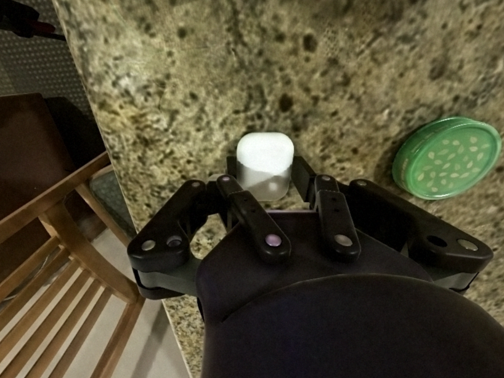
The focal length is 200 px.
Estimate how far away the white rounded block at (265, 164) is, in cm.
16.8
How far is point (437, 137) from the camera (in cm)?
14.8
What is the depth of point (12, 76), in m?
1.049
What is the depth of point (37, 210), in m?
0.479
